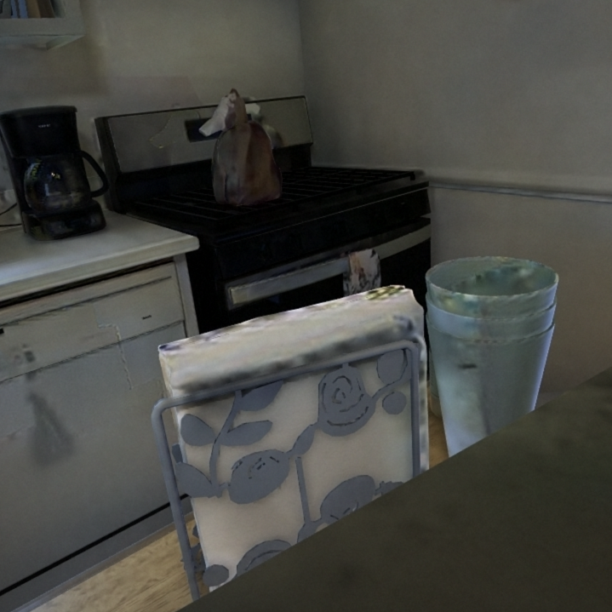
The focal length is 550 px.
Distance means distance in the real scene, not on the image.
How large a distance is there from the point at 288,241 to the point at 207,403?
44.76 inches

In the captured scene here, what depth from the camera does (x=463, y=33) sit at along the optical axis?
153.9cm

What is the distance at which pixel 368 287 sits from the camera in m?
1.522

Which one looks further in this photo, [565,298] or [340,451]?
[565,298]

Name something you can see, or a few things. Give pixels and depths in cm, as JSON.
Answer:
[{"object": "pale blue cup", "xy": [499, 294], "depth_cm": 43.8}, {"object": "bag", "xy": [254, 168], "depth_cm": 140.2}, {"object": "coffee maker", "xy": [49, 136], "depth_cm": 135.0}]

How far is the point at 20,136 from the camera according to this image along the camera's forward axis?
52.29 inches

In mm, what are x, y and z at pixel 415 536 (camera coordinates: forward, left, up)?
(117, -23, -49)

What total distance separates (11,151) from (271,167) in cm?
65.4

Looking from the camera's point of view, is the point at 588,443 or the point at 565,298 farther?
the point at 565,298

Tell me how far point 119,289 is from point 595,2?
1269 millimetres

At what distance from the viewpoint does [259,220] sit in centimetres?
138.8

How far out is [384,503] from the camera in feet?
0.416

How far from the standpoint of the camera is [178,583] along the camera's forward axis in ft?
1.195

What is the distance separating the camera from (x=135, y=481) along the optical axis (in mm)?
1374

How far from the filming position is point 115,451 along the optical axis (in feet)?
4.328

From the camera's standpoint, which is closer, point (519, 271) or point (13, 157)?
point (519, 271)

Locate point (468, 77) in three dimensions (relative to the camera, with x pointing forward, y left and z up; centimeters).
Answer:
(156.7, -46.5, 65.5)

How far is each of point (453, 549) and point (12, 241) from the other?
1.537 m
